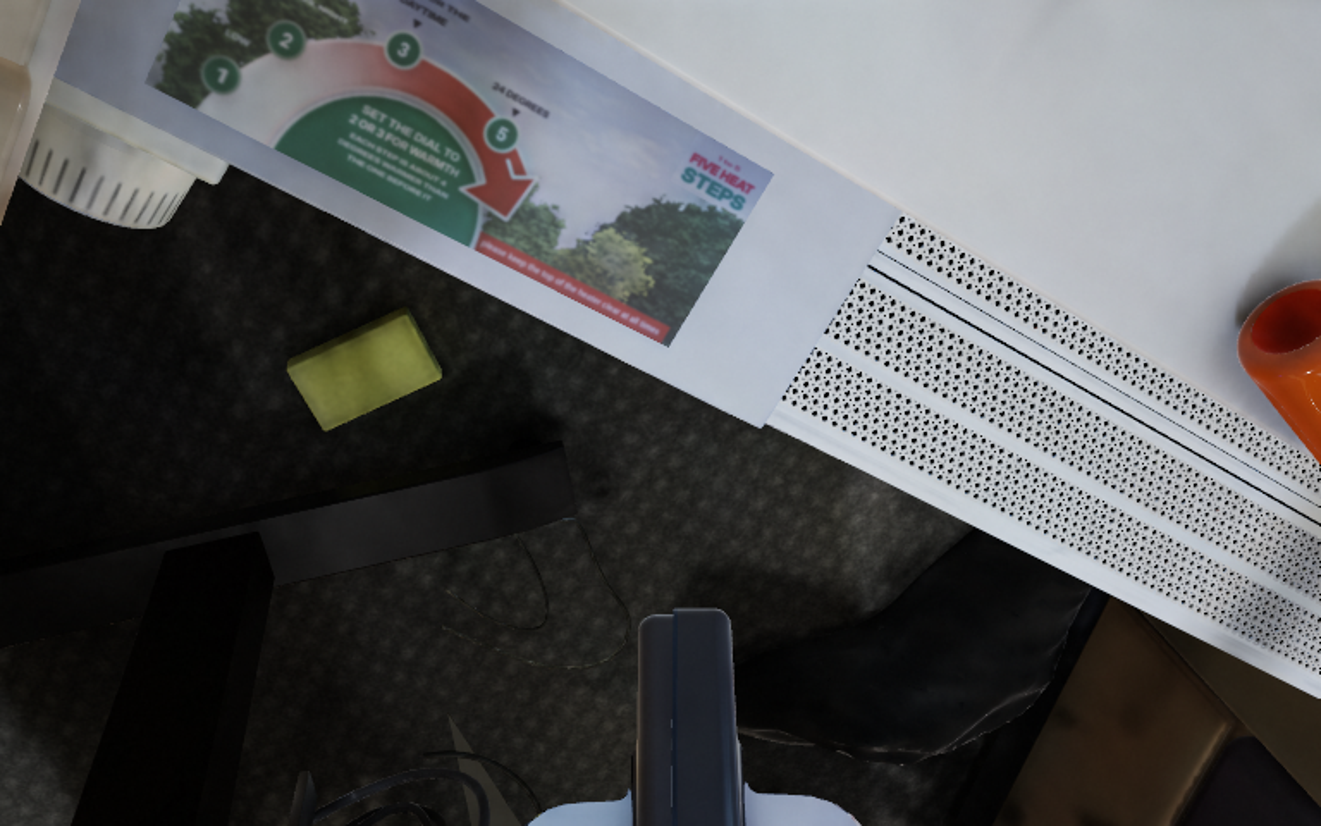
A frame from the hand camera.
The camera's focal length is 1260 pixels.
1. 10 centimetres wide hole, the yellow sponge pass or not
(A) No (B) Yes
(B)
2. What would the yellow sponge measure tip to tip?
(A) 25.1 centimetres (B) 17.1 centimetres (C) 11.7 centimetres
(C)
